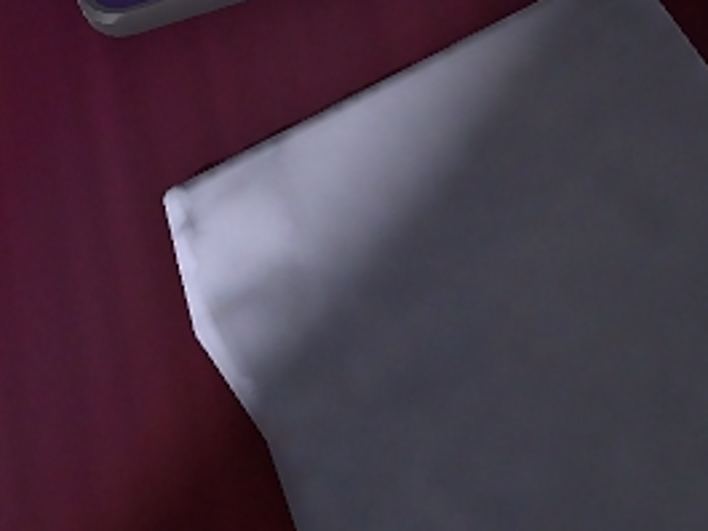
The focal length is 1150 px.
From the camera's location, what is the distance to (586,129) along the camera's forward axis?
7.72 inches

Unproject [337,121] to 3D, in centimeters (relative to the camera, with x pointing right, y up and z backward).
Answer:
(-0.3, 2.5, -20.3)

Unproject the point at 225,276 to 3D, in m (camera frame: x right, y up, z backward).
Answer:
(-0.022, -0.002, -0.196)

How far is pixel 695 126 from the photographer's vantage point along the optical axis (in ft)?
0.638

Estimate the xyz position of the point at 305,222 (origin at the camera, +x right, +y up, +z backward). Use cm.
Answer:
(-0.8, 0.7, -19.7)

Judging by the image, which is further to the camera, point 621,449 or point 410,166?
point 410,166

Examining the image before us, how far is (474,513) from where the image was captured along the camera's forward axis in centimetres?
17.7

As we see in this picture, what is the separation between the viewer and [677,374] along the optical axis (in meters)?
0.180

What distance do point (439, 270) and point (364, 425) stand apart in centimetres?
2.8

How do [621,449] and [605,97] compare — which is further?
[605,97]

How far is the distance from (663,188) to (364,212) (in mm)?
48

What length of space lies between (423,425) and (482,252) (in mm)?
30

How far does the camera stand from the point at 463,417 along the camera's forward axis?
18.2 cm

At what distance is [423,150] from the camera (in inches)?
7.82

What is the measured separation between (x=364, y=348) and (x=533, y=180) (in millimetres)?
40

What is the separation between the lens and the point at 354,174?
19.9cm

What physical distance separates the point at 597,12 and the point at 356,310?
2.65 inches

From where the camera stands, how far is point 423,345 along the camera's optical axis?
18.7 cm

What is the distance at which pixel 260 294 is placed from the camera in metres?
0.193

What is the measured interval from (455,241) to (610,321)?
0.091ft
